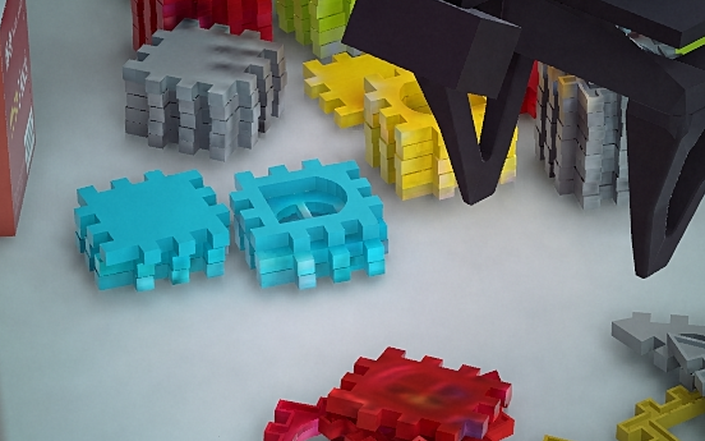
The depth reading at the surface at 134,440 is 99.7 centimetres.
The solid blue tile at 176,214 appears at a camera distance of 108.3 centimetres.
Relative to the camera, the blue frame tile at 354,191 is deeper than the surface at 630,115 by 20.0 centimetres.
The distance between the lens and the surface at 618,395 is 101.7 centimetres.
